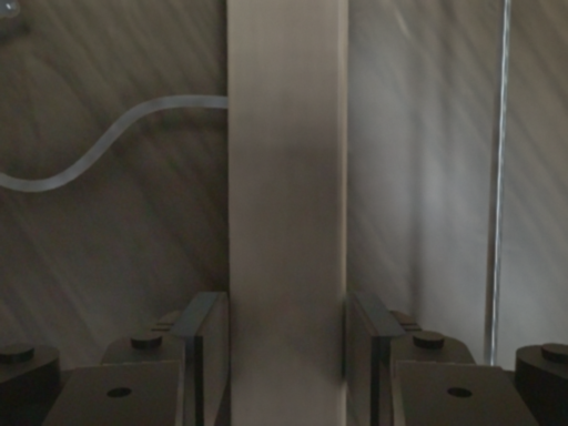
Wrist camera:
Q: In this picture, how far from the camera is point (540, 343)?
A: 14.3 cm.
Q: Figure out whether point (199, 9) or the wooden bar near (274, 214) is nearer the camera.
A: The wooden bar near (274, 214).
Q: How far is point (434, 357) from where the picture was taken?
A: 7.8 cm.
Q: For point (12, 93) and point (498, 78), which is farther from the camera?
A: Point (12, 93).
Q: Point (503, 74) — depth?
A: 11.3 cm.
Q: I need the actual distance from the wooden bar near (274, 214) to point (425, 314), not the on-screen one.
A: 5.6 cm.
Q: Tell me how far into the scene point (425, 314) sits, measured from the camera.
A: 14.3 cm.
